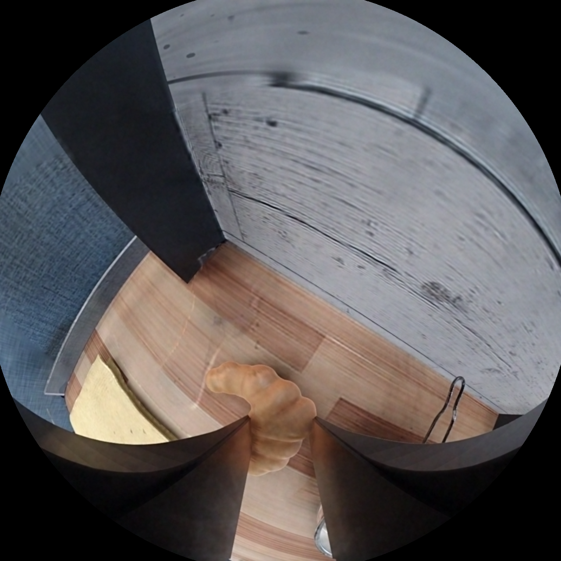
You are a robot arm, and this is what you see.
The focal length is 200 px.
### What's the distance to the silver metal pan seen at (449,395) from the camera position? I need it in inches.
2.9

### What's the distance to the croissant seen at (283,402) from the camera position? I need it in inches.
2.9

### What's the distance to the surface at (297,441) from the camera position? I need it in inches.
2.7

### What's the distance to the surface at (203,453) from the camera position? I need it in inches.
1.2

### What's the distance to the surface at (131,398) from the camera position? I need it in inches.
4.0

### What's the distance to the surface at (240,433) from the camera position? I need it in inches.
2.1

